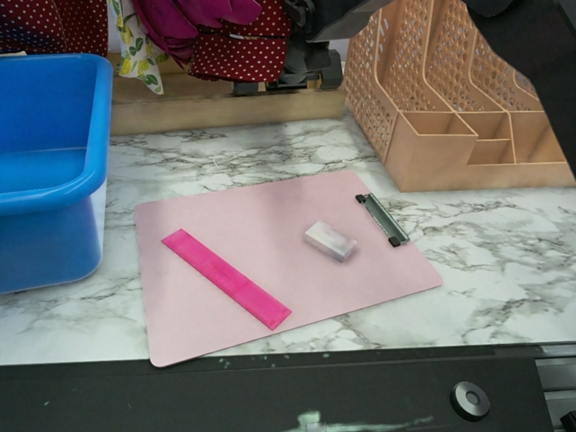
Between the flat pink strip near (266, 305) and the peach desk organizer near (476, 154), the distance is 0.382 metres.
From the lens, the pink clipboard near (391, 260) is about 0.426 metres away.
The depth of the point at (18, 245) is 0.318 metres.
The distance between the lens and the flat pink strip near (266, 305) is 0.366 metres.
Of the point at (27, 13) and the peach desk organizer near (476, 154), the one in front from the camera's view is the point at (27, 13).
The estimated depth of the point at (483, 275) from the camera is 0.423 metres.
